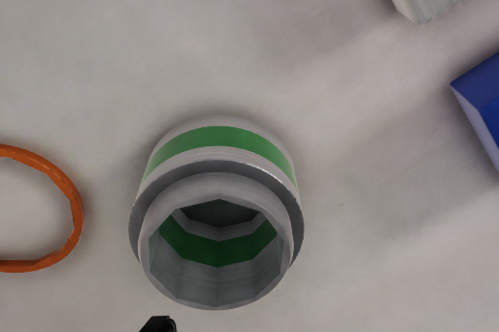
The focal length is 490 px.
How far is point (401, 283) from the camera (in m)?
0.214
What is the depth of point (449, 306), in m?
0.224
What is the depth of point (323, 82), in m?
0.166
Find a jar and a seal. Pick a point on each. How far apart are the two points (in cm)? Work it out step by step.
Jar: pixel (208, 252), depth ≈ 16.9 cm
Seal: pixel (51, 169), depth ≈ 16.5 cm
Difference across the image ≈ 5.9 cm
Depth difference = 16.9 - 16.5 = 0.4 cm
Total distance = √(difference across the image² + depth difference²) = √(5.9² + 0.4²) = 5.9 cm
